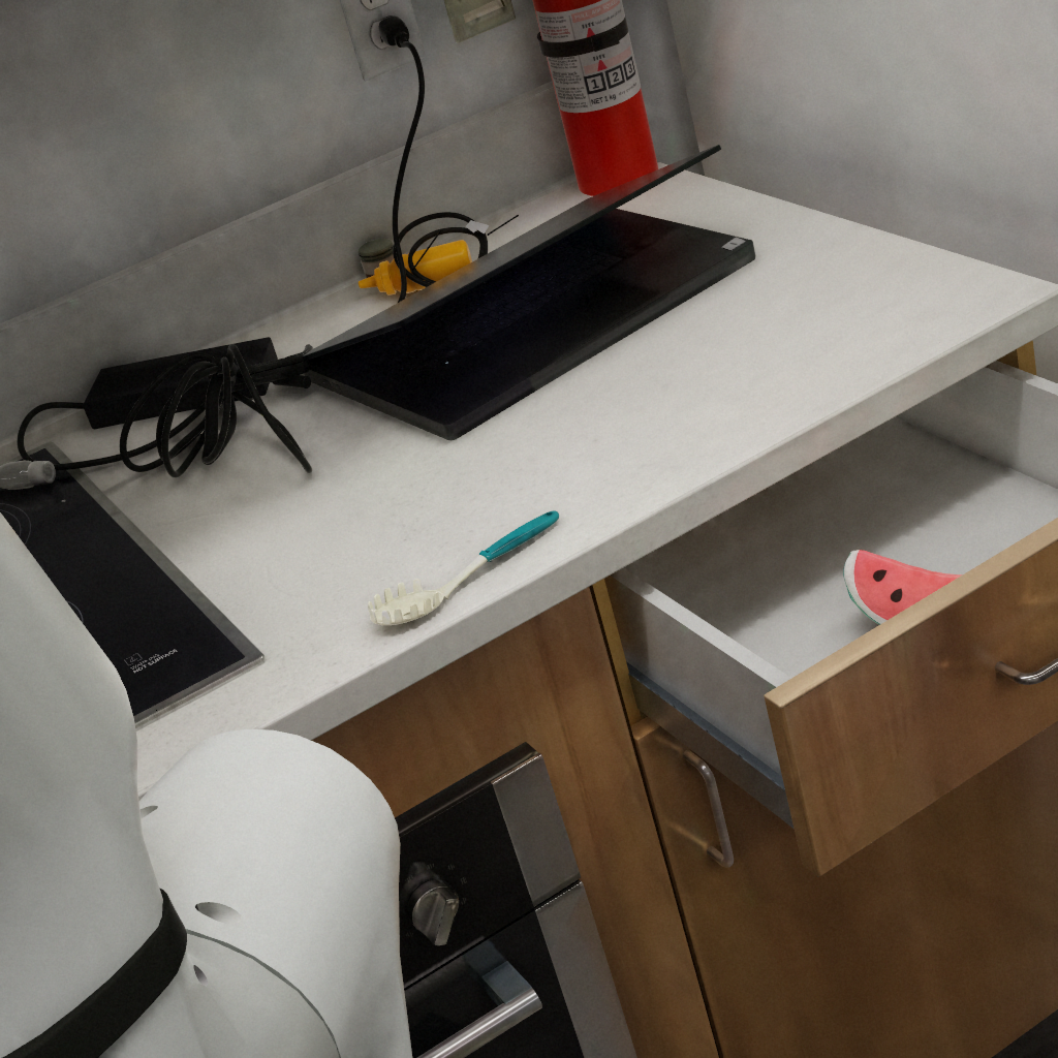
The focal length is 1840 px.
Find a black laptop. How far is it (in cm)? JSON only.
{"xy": [495, 314], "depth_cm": 164.1}
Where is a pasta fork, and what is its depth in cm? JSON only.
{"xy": [408, 605], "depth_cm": 129.3}
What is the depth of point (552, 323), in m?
1.60
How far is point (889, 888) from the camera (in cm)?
164.0
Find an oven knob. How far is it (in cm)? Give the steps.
Position in the image: (425, 909)
Edges: (423, 933), (441, 880)
Size in pixels = sqrt((441 - 423)^2 + (933 - 880)^2) = 56 px
Actual size ≈ 4.0 cm
Distance = focal length * actual size / size in pixels = 1840 * 4.0 / 56 = 131.4 cm
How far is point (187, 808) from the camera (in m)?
0.63
